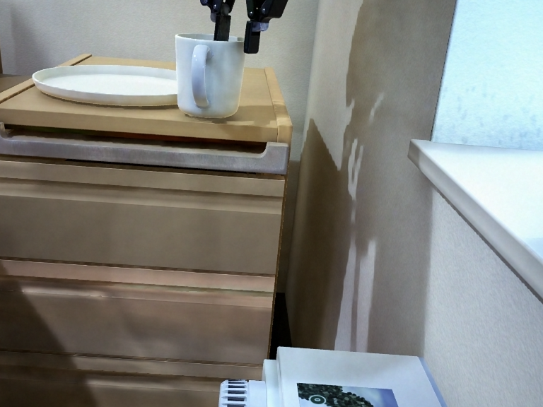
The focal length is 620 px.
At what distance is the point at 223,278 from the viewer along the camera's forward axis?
0.831 m

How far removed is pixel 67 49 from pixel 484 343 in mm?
1275

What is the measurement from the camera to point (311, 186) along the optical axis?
51.82 inches

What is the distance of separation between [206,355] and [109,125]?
0.345m

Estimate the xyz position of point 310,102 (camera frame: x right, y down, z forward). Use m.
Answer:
(0.089, -0.234, 1.448)

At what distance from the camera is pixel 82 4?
1407mm

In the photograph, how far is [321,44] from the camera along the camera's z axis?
1.332 meters

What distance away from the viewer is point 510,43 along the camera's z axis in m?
0.540

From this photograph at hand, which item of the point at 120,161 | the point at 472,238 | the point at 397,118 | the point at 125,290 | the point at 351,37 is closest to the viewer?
the point at 472,238

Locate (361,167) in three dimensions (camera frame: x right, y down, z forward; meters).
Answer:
(0.121, -0.049, 0.843)

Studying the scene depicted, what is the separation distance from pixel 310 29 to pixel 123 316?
878 mm

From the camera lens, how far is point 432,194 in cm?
55.0

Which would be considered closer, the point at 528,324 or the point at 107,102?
the point at 528,324

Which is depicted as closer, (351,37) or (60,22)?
(351,37)

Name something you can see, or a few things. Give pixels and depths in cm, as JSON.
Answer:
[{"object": "white mug", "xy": [196, 79], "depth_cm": 72.0}, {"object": "cabinet drawer", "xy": [131, 222], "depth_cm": 79.7}, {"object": "white plate", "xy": [114, 90], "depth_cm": 89.1}]

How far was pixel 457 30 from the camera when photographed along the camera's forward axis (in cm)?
53.4

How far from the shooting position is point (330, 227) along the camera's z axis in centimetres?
104.8

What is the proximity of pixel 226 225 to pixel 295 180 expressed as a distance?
0.783 m
